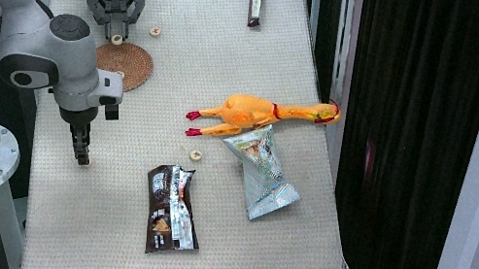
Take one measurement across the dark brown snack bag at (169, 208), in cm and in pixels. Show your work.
Physical size ≈ 8.4 cm
Edges: (148, 209), (191, 207)
Size in the image = √((191 - 148)² + (209 - 207)²) = 43 px
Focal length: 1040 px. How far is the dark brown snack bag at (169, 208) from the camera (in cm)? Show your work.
Distance = focal length × physical size / size in the image = 1040 × 8.4 / 43 = 203.2 cm
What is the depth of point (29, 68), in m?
1.842
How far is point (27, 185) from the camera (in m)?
2.846
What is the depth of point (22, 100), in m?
2.618
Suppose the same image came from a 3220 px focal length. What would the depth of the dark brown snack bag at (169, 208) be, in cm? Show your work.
Distance = focal length × physical size / size in the image = 3220 × 8.4 / 43 = 629.0 cm
